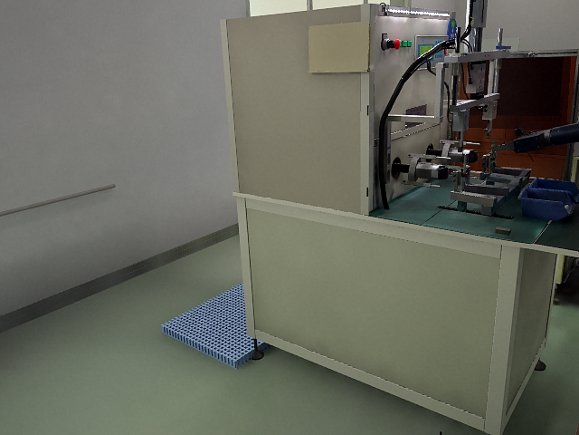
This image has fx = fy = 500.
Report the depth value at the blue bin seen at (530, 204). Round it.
141 cm.

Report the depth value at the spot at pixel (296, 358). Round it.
206 cm.

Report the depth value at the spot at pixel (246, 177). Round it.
180 cm.

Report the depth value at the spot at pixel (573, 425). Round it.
163 cm.

